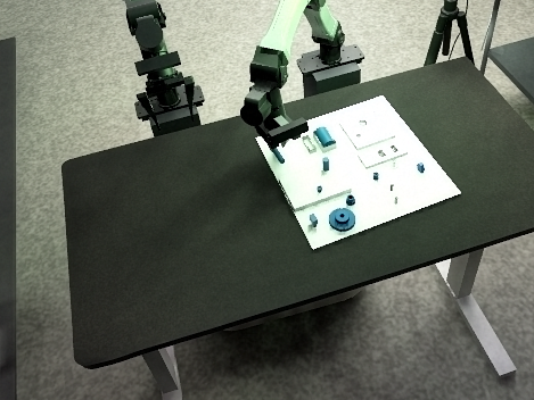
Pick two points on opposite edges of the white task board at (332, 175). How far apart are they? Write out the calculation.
Actual size ≈ 38.6 cm
Endpoints: (284, 194), (421, 142)
Size in the image = √((421 - 284)² + (194 - 142)²) = 147 px
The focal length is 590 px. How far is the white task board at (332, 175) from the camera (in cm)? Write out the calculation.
Distance = focal length × actual size / size in the image = 590 × 38.6 / 147 = 154.9 cm
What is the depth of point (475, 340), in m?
2.00
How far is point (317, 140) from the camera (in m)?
1.54
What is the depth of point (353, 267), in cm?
128.5
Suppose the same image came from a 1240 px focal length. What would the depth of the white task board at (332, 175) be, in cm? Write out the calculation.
Distance = focal length × actual size / size in the image = 1240 × 38.6 / 147 = 325.6 cm
